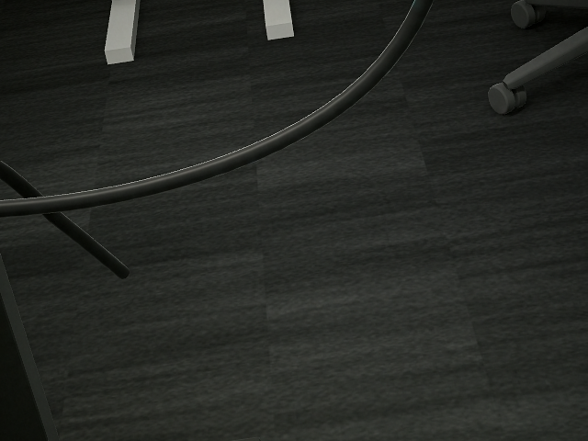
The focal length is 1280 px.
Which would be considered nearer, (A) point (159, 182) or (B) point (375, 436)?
(A) point (159, 182)

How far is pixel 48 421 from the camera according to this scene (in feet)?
5.308

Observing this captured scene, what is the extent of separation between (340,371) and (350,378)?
0.86 inches

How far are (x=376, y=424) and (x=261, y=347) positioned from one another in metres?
0.255

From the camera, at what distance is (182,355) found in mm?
1939

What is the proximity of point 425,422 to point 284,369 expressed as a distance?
0.242m

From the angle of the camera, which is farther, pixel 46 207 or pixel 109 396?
pixel 109 396

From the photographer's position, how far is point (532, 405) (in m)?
1.740

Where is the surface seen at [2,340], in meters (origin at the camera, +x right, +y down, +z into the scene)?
(-0.343, 0.141, 1.510)

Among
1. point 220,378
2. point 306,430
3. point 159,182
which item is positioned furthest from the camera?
point 220,378

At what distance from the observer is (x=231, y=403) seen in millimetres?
1830

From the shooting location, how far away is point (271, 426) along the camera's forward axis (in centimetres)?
177.7

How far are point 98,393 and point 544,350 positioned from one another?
65.1 cm

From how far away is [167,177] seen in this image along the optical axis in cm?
32.7

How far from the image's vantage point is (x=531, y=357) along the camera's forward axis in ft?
5.981

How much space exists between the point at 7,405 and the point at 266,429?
381 mm

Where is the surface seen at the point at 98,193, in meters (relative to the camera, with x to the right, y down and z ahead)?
(-0.050, -0.007, 0.327)

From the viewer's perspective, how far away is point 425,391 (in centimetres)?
179.4

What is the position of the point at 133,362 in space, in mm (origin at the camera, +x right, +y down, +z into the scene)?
(-242, 215, 1941)

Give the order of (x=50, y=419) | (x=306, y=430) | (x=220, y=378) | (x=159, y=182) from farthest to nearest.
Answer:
(x=220, y=378) → (x=306, y=430) → (x=50, y=419) → (x=159, y=182)

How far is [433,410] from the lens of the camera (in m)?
1.760

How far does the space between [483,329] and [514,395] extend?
0.154m

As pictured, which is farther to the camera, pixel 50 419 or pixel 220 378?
pixel 220 378
